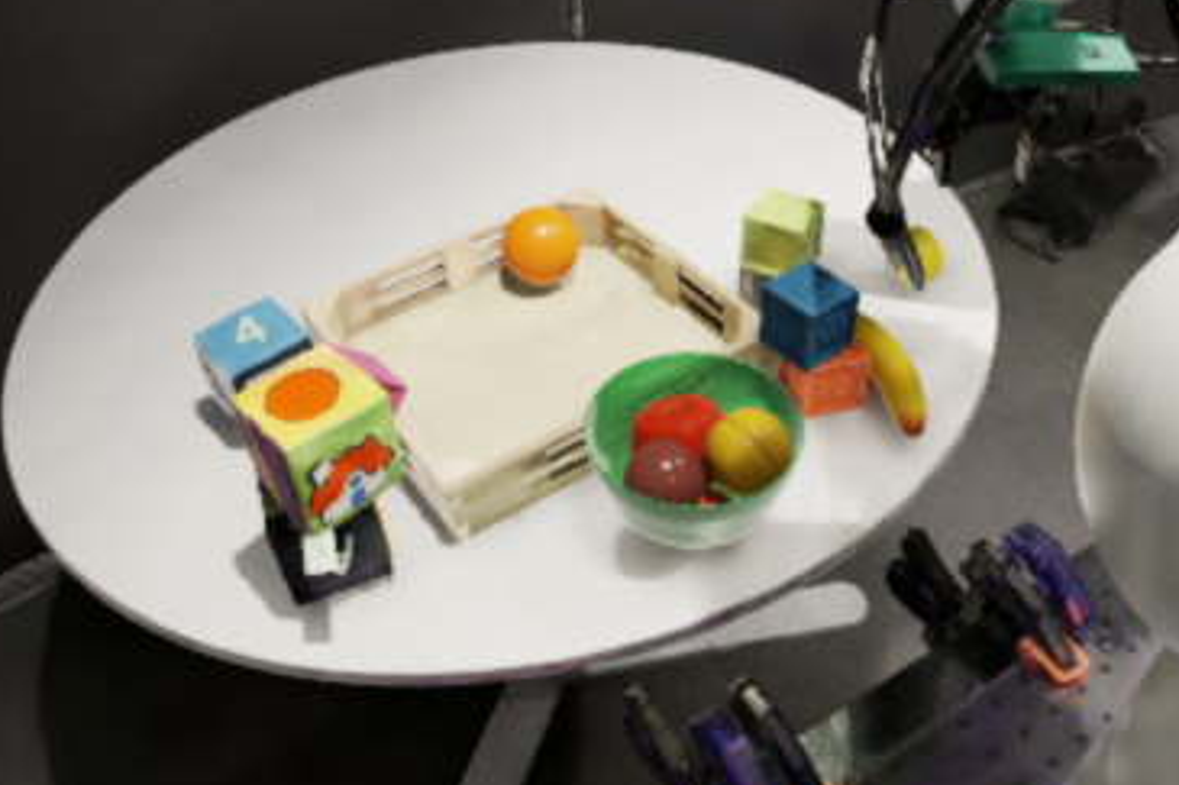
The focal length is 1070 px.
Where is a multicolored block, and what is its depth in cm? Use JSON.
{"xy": [311, 460], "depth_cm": 62.8}
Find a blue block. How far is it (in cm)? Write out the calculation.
Location: (792, 324)
Edges: (779, 354), (833, 274)
Apparent size = √((833 - 779)² + (354 - 274)²) = 97 px
Real size ≈ 7.5 cm
Distance = focal length × real size / apparent size = 1070 × 7.5 / 97 = 82.7 cm
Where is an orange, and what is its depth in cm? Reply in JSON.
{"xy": [547, 256], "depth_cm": 91.3}
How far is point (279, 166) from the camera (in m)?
1.159
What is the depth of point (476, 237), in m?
0.940
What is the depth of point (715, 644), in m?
1.572
